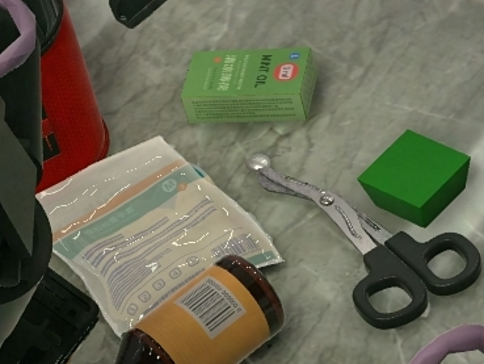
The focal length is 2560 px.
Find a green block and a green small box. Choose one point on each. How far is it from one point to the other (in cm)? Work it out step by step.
Green block: pixel (417, 195), depth ≈ 121.8 cm
Green small box: pixel (262, 76), depth ≈ 130.6 cm
Gap in the image plane ≈ 9.3 cm
Depth gap = 130.6 - 121.8 = 8.8 cm
Straight-line distance = √(gap in the image plane² + depth gap²) = √(9.3² + 8.8²) = 12.8 cm
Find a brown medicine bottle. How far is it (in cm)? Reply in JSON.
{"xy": [194, 354], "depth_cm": 115.4}
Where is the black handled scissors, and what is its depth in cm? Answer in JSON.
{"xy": [396, 263], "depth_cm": 120.5}
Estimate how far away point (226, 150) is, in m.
1.301
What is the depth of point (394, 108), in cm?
129.7
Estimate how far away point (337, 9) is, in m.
1.364
